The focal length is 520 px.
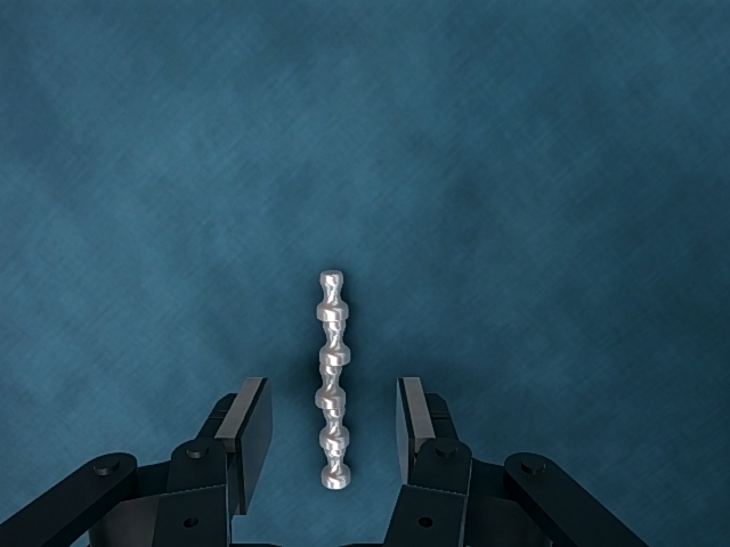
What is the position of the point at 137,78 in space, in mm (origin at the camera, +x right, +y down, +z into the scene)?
(-71, -61, 162)

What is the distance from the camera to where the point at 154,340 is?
0.601ft

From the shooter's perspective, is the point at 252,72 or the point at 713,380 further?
the point at 713,380

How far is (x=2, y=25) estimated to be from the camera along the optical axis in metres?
0.159

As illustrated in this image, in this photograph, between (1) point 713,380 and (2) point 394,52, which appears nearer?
(2) point 394,52

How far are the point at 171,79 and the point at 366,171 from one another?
0.067 m

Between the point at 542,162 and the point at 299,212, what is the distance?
80 millimetres

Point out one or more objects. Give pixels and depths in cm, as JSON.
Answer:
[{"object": "white knobbly rod", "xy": [333, 445], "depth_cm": 18.2}]

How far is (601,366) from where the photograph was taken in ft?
0.609

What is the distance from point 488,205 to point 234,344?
0.326 ft

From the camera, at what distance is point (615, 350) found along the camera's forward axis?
0.604ft

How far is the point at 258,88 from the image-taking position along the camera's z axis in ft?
0.535

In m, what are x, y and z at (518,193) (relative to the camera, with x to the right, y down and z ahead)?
(0.050, -0.026, 0.171)

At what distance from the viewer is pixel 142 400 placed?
0.189 meters

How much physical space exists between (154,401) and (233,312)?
0.046m

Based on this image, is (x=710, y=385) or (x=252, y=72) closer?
(x=252, y=72)

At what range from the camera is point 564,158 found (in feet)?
0.552

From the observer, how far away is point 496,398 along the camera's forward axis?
189mm
